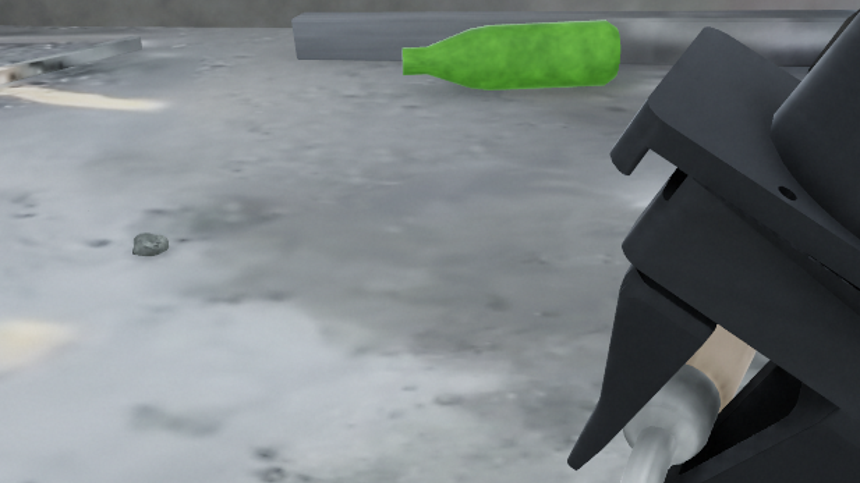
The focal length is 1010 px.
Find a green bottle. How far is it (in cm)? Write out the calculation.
Pixel: (530, 49)
Edge pixels: (402, 61), (620, 52)
Span in pixels = √((620 - 402)² + (61 - 52)²) = 218 px
Actual span ≈ 21.9 cm
Depth = focal length × actual span / span in pixels = 1010 × 21.9 / 218 = 101.5 cm
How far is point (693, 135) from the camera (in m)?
0.19
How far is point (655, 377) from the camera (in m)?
0.22
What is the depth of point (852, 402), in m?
0.20
